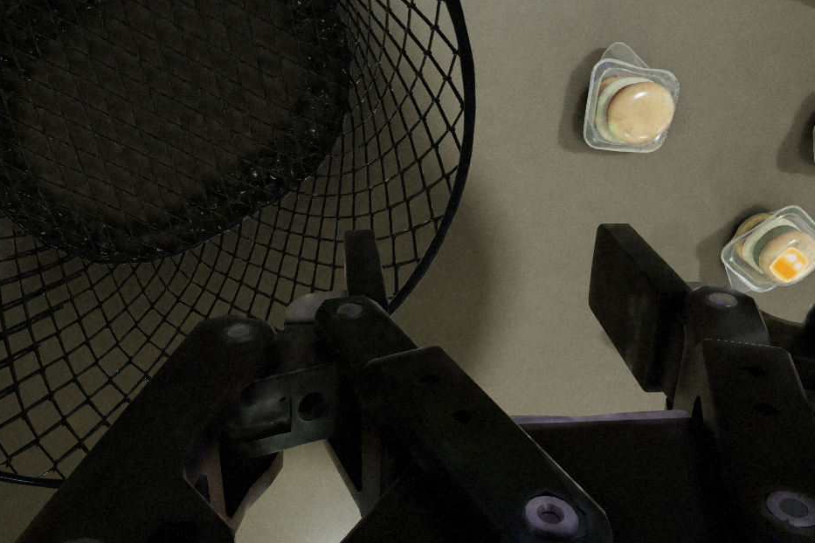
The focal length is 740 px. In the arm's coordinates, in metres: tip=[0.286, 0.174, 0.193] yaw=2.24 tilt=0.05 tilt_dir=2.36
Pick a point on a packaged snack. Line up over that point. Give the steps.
Packaged snack: at (640, 120)
Spot straight below the gripper: (401, 126)
Gap right in the picture ≈ 0.086 m
Gap up in the picture ≈ 0.007 m
Picture right, in the arm's axes = (cos(yaw), sin(yaw)) = (cos(2.24), sin(2.24)) = (-0.620, 0.784)
Picture up, in the arm's axes = (-sin(yaw), cos(yaw)) = (-0.784, -0.620)
Move = gap right * picture right + gap up * picture up = 0.086 * (-0.620, 0.784) + 0.007 * (-0.784, -0.620) = (-0.059, 0.063) m
Target = tip + move = (0.286, 0.174) + (-0.059, 0.063) = (0.227, 0.237) m
Length of the move = sqrt((-0.059)^2 + 0.063^2) = 0.086 m
Lined up to begin with (within 0.02 m)? 0.086 >= 0.02, so no
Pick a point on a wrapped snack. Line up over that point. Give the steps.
Wrapped snack: at (791, 244)
Spot straight below the gripper: (401, 126)
Gap right in the picture ≈ 0.158 m
Gap up in the picture ≈ -0.046 m
Picture right, in the arm's axes = (cos(yaw), sin(yaw)) = (cos(2.24), sin(2.24)) = (-0.620, 0.784)
Picture up, in the arm's axes = (-sin(yaw), cos(yaw)) = (-0.784, -0.620)
Move = gap right * picture right + gap up * picture up = 0.158 * (-0.620, 0.784) + (-0.046) * (-0.784, -0.620) = (-0.062, 0.152) m
Target = tip + move = (0.286, 0.174) + (-0.062, 0.152) = (0.224, 0.326) m
Length of the move = sqrt((-0.062)^2 + 0.152^2) = 0.164 m
Lined up to begin with (within 0.02 m)? 0.164 >= 0.02, so no
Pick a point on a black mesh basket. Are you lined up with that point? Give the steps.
Black mesh basket: at (466, 61)
Spot straight below the gripper: (401, 126)
Gap right in the picture ≈ 0.000 m
Gap up in the picture ≈ 0.043 m
Picture right, in the arm's axes = (cos(yaw), sin(yaw)) = (cos(2.24), sin(2.24)) = (-0.620, 0.784)
Picture up, in the arm's axes = (-sin(yaw), cos(yaw)) = (-0.784, -0.620)
Move = gap right * picture right + gap up * picture up = 0.000 * (-0.620, 0.784) + 0.043 * (-0.784, -0.620) = (-0.034, -0.027) m
Target = tip + move = (0.286, 0.174) + (-0.034, -0.027) = (0.252, 0.147) m
Length of the move = sqrt((-0.034)^2 + (-0.027)^2) = 0.043 m
Lined up (within 0.02 m)? 0.043 >= 0.02, so no
